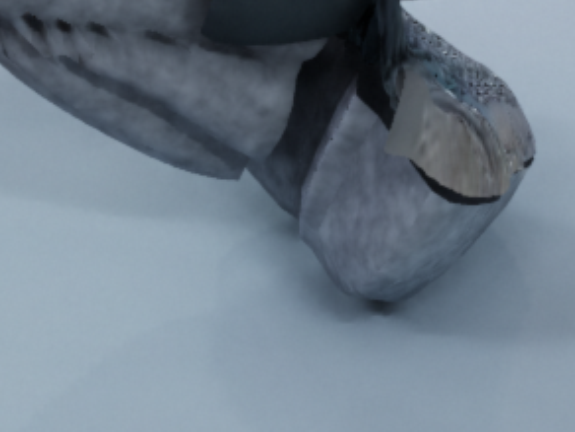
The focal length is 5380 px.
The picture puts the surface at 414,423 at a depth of 75.0 centimetres.
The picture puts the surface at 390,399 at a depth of 75.6 centimetres.
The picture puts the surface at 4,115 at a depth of 83.7 centimetres.
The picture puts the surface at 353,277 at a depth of 76.5 centimetres.
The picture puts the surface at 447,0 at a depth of 87.8 centimetres.
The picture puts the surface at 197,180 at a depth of 81.7 centimetres.
